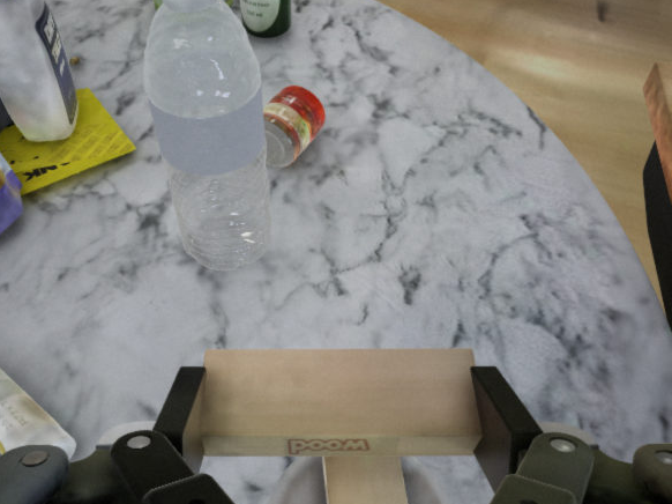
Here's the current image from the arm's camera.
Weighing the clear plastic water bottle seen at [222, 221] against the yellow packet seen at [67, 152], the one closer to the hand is the clear plastic water bottle.
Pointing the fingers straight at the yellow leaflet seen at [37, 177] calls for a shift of 213 millimetres to the left and 19 millimetres up.
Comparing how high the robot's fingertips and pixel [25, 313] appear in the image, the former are lower.
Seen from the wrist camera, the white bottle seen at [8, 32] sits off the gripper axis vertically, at 123 millimetres up.
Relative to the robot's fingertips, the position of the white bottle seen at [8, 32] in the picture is higher.
